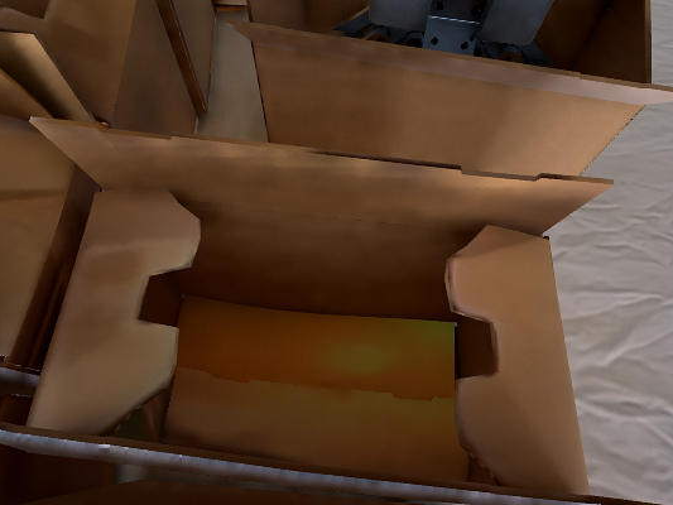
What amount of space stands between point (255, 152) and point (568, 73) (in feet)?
0.400

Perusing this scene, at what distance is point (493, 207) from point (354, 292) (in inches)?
4.65

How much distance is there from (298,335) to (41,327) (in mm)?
160

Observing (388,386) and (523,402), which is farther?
(388,386)

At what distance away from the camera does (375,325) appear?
0.317 metres

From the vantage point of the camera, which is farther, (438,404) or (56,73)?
(438,404)

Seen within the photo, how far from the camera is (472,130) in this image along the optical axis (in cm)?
26.5

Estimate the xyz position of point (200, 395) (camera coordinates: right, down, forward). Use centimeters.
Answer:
(-8.6, 9.0, 29.5)

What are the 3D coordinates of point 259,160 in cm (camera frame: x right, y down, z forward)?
(-2.6, -3.1, 15.9)

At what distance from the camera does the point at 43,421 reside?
0.524 feet

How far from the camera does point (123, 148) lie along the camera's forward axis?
162 millimetres

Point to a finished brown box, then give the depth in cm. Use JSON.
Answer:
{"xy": [265, 374], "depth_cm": 30.2}

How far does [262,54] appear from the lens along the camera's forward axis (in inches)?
9.53

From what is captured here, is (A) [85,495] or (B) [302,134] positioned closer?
(A) [85,495]

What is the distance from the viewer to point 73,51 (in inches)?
8.50

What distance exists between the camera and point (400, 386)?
30.2cm

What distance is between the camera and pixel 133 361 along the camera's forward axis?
16.2 centimetres

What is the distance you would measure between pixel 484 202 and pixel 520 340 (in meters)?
0.052
